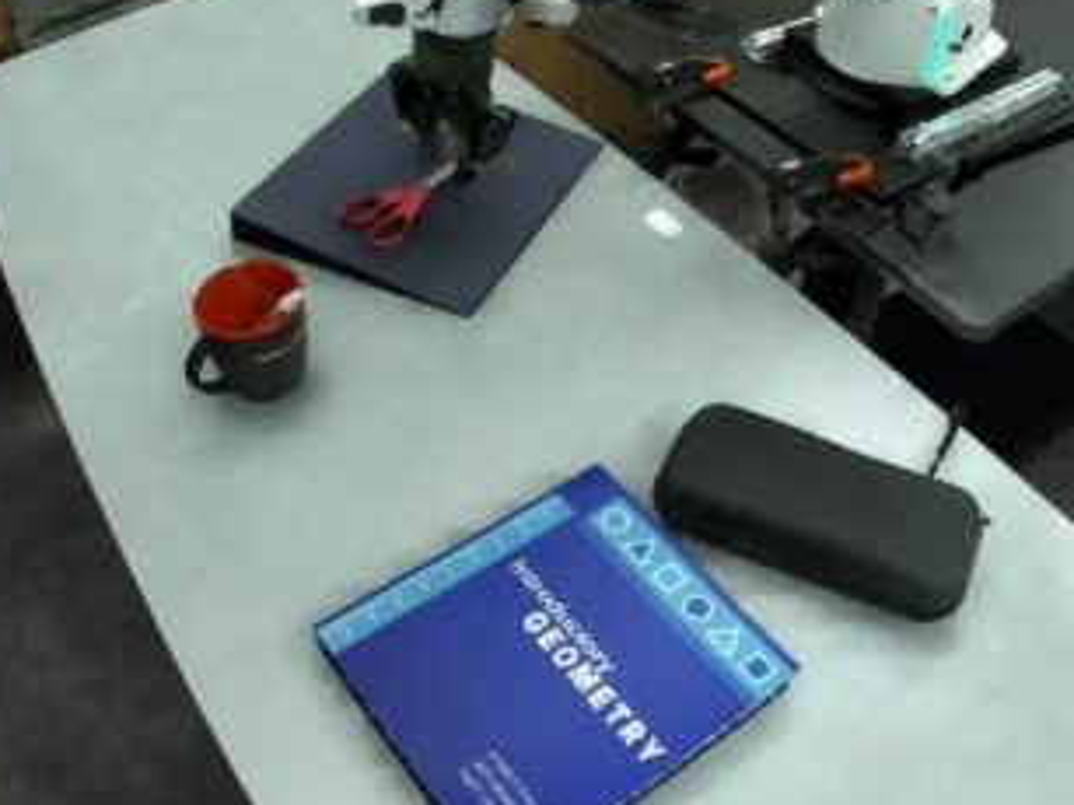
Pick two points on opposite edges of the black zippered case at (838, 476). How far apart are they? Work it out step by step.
Actual size ≈ 22.7 cm
Edge pixels: (686, 420), (982, 529)
Apparent size = √((982 − 686)² + (529 − 420)²) = 315 px
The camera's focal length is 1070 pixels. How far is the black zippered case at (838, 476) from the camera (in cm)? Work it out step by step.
Depth = focal length × actual size ÷ apparent size = 1070 × 22.7 ÷ 315 = 77.1 cm
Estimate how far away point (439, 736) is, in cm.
61.4
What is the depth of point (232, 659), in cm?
68.3
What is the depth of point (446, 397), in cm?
85.3
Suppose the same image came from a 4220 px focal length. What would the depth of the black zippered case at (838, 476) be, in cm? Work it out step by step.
Depth = focal length × actual size ÷ apparent size = 4220 × 22.7 ÷ 315 = 304.1 cm
